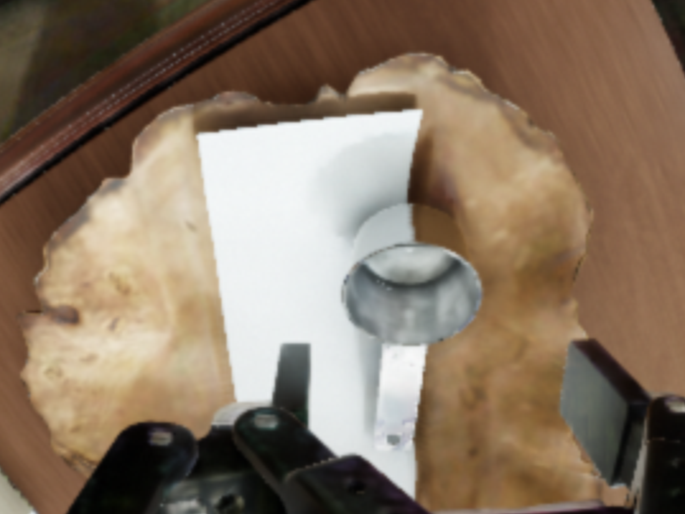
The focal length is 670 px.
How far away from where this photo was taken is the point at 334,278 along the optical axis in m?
0.278

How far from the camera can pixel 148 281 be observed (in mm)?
255

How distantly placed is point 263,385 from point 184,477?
0.188 m

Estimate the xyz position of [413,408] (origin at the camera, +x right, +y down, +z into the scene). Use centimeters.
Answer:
(3.1, 6.6, 28.5)

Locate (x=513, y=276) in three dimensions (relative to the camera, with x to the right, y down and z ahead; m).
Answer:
(0.069, 0.008, 0.264)

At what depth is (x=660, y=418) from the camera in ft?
0.374

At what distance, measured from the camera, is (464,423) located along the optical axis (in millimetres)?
297

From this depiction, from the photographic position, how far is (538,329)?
26.4 centimetres

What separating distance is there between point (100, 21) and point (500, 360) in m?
0.554

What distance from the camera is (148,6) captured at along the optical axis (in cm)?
63.0

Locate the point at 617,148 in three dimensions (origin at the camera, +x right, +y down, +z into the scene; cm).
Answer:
(12.4, -4.9, 28.2)

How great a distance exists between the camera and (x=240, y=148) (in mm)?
229

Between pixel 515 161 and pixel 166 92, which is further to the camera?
pixel 166 92

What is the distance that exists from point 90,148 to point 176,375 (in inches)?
4.16

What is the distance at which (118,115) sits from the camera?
0.947 ft

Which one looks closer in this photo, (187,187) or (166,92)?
(187,187)

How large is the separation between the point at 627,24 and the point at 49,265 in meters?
0.262

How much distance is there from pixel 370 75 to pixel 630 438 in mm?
149

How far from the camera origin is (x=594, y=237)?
0.293 metres

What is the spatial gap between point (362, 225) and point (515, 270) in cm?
6.4
